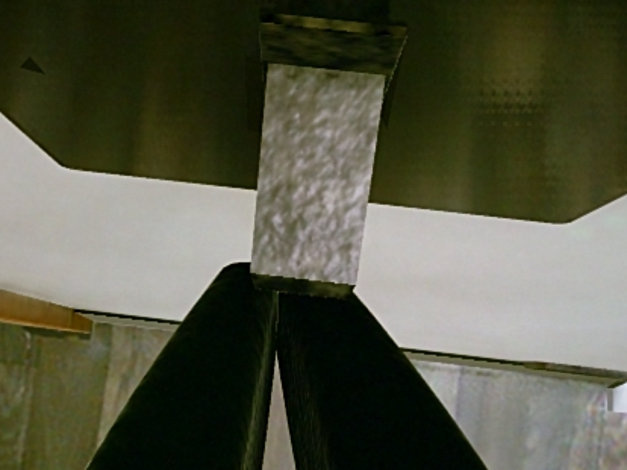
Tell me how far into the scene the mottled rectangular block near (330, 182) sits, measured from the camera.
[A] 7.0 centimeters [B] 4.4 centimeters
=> [A]
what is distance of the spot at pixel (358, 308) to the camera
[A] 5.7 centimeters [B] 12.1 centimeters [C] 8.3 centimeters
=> [C]
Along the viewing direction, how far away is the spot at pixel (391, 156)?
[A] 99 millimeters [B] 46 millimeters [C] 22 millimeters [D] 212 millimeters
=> [A]
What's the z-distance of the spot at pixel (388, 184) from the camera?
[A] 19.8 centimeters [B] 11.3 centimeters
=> [B]
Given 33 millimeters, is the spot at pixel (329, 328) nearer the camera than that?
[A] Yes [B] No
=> [B]
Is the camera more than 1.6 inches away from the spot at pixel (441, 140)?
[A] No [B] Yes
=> [B]
